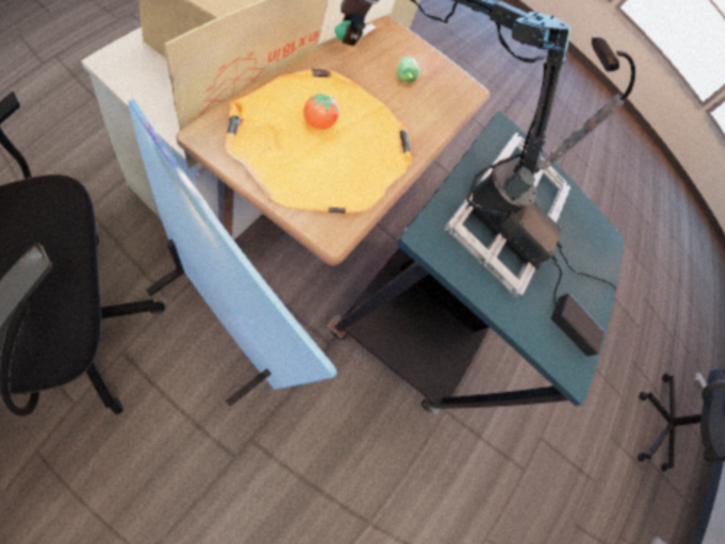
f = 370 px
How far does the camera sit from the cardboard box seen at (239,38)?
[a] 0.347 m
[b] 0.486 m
b
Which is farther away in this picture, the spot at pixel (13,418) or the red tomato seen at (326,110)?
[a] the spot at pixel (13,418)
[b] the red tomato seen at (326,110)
a
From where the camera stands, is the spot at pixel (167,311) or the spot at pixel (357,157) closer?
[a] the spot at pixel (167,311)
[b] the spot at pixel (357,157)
b
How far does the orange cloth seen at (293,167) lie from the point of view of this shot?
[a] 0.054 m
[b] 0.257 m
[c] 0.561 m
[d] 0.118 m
c
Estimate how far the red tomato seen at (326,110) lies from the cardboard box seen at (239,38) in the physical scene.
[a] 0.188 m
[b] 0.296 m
a
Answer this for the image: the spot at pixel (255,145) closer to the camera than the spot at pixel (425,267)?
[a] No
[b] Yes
b
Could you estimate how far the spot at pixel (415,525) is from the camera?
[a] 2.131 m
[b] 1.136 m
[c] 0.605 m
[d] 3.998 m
b
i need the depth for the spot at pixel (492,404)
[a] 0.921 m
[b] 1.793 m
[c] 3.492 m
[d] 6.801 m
a
